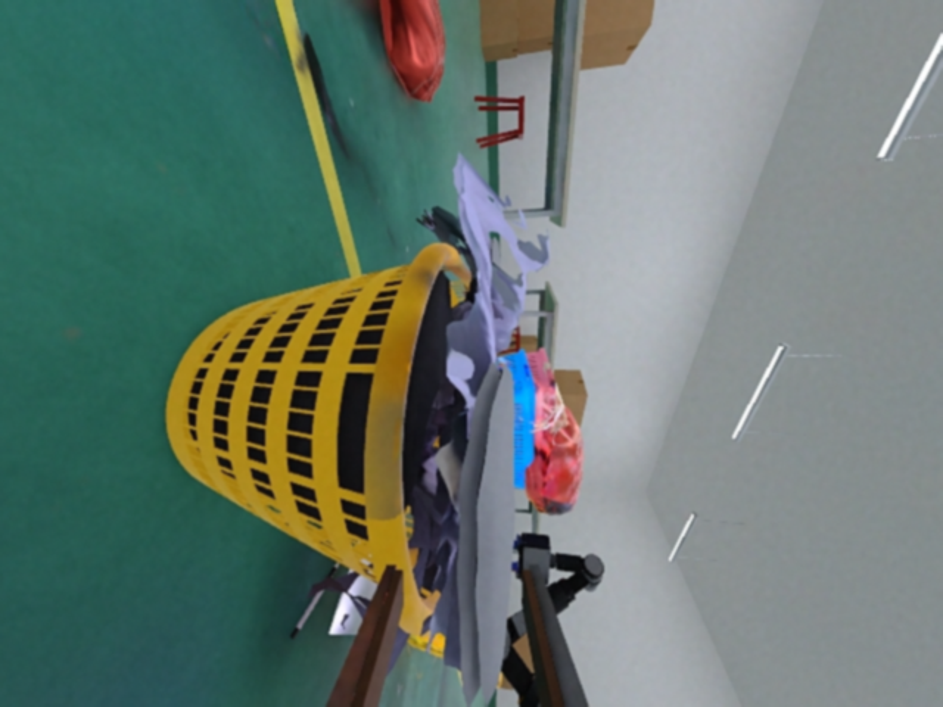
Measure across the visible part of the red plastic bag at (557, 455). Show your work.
Actual size ≈ 38.1 cm
Edges: (544, 512), (569, 409)
Apparent size = √((569 − 544)² + (512 − 409)²) = 106 px
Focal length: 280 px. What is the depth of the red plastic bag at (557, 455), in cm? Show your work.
Depth = focal length × actual size ÷ apparent size = 280 × 38.1 ÷ 106 = 100.6 cm
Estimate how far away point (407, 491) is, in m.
0.210
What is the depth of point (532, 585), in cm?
10.0
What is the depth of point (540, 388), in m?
0.922
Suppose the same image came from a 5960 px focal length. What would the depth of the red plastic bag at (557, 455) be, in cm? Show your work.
Depth = focal length × actual size ÷ apparent size = 5960 × 38.1 ÷ 106 = 2142.2 cm
